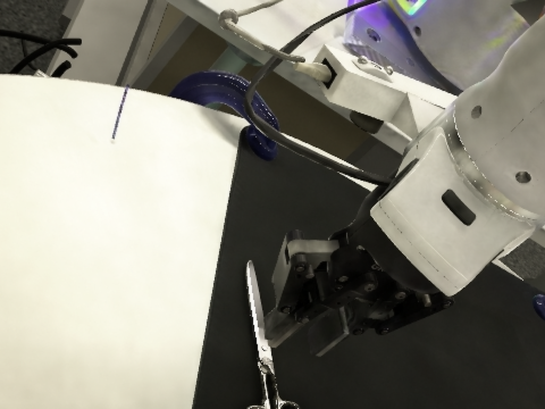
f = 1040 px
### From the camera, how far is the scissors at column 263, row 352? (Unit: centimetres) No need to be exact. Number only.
73

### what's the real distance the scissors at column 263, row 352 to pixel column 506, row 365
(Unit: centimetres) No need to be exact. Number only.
27

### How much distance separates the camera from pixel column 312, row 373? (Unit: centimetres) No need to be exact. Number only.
76

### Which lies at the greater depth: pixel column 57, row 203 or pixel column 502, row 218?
pixel column 57, row 203

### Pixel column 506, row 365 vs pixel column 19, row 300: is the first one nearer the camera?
no

